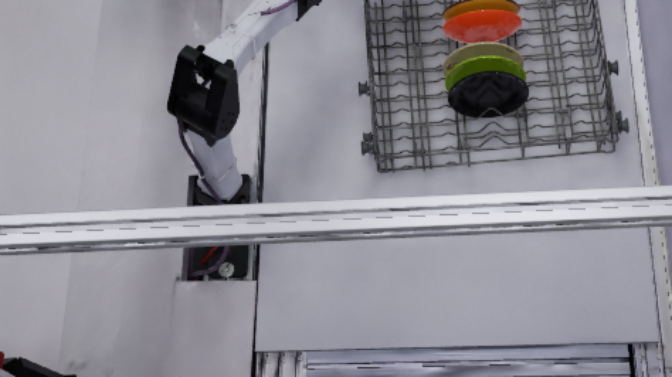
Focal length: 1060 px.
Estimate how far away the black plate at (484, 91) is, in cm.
200.1
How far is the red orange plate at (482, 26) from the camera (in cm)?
201.3
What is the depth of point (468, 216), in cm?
94.9
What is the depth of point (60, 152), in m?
2.025
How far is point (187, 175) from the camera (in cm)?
199.9
